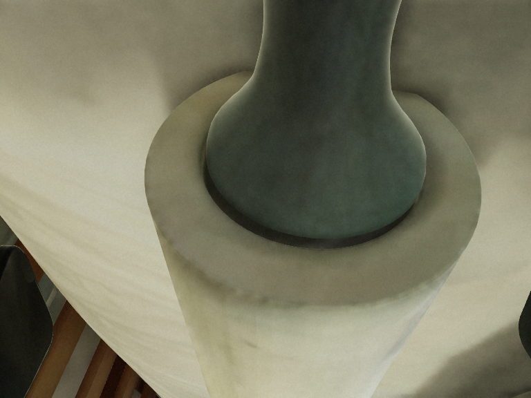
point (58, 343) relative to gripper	18.2 centimeters to the left / 25.2 centimeters down / 19.6 centimeters forward
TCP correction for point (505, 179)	5.5 centimeters to the right / 0.3 centimeters up
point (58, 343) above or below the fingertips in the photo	below
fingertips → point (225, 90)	3.6 centimeters
